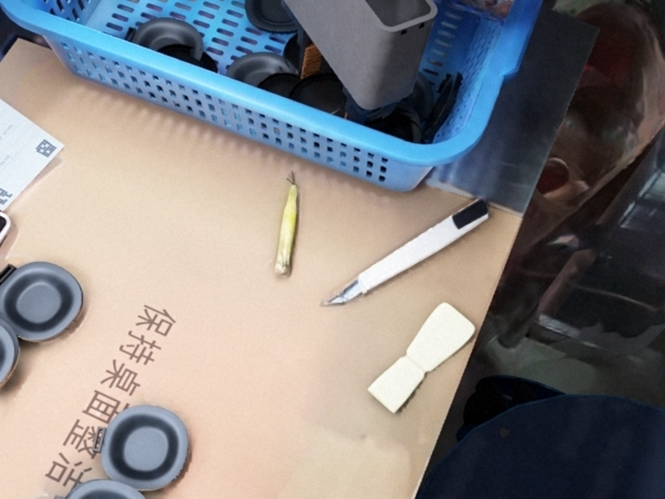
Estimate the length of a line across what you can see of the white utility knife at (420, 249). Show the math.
Actual size ≈ 15.1 cm
Edge pixels: (336, 302), (487, 207)
Size in the image = √((487 − 336)² + (302 − 207)²) = 178 px
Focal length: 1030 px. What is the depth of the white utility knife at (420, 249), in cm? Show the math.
Depth = focal length × actual size / size in the image = 1030 × 15.1 / 178 = 87.4 cm
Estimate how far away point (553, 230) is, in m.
1.18
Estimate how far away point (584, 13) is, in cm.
116.1
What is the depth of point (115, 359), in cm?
78.1
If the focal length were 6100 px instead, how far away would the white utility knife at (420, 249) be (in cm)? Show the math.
Depth = focal length × actual size / size in the image = 6100 × 15.1 / 178 = 517.5 cm
